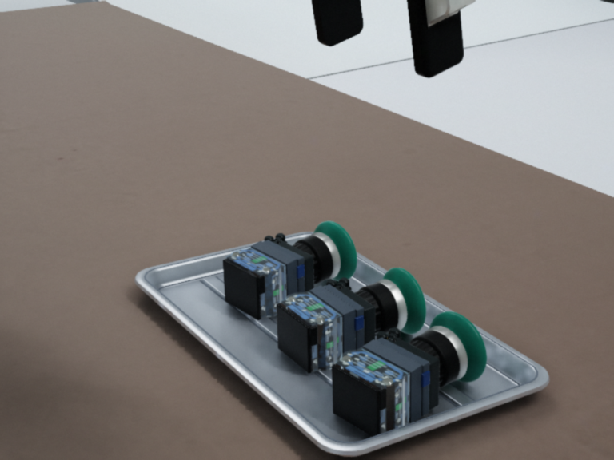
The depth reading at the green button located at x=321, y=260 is 0.693m.
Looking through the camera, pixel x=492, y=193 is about 0.879m away.
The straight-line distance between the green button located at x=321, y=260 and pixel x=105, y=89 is 0.508m.
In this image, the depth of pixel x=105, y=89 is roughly 1.128m.
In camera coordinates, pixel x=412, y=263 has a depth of 0.757m.
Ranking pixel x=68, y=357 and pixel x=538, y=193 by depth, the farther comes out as pixel x=538, y=193.
